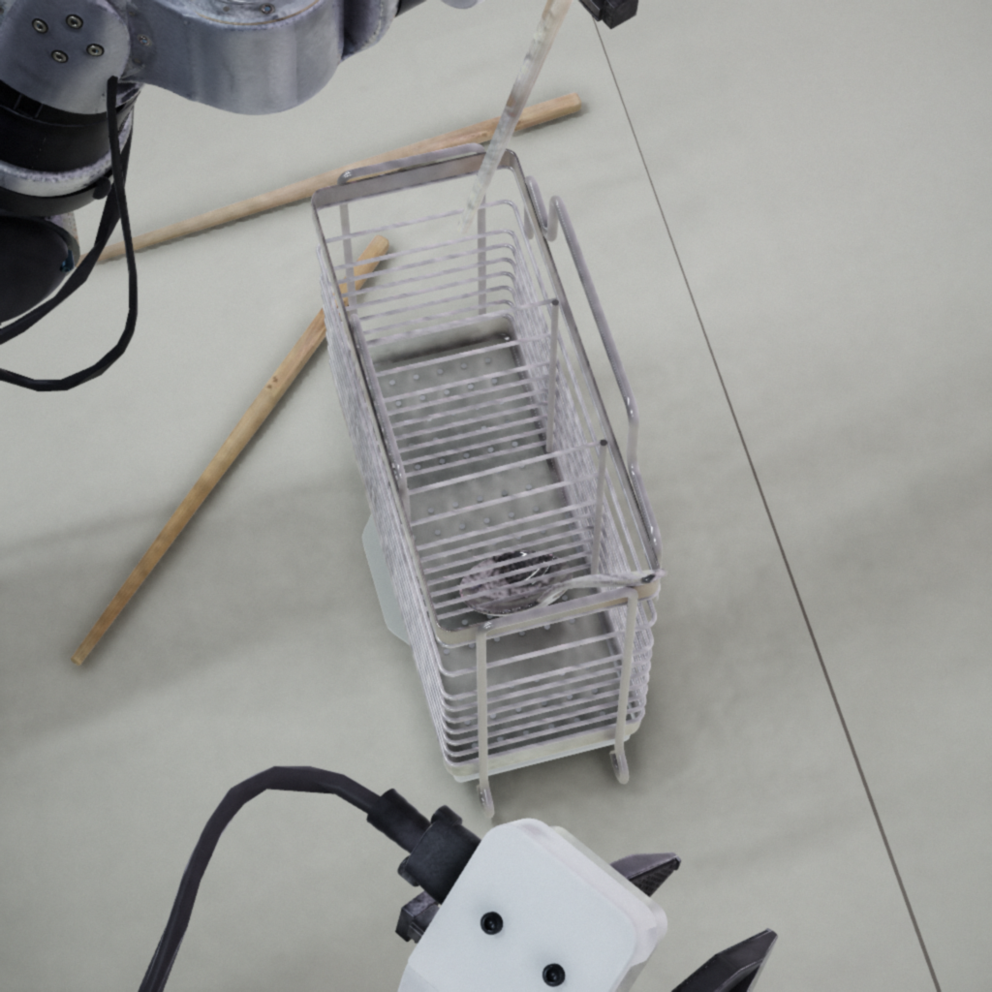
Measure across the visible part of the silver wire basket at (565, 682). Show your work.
Physical size ≈ 23.9 cm
Edges: (438, 150), (554, 759)
Size in pixels = √((554 - 438)² + (759 - 150)²) = 620 px
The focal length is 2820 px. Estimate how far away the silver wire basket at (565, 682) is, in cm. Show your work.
Depth = focal length × physical size / size in pixels = 2820 × 23.9 / 620 = 108.7 cm
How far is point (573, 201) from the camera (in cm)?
125.9
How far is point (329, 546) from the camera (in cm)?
117.1
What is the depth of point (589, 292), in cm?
101.2
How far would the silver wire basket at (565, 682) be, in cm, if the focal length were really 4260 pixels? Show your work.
Depth = focal length × physical size / size in pixels = 4260 × 23.9 / 620 = 164.2 cm
